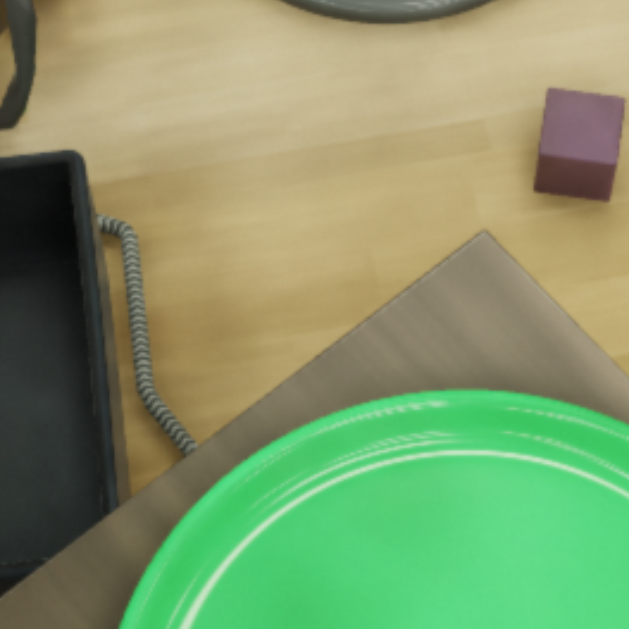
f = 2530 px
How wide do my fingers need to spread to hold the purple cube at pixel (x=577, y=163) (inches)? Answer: 1.0
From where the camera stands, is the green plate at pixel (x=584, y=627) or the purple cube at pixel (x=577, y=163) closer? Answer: green plate
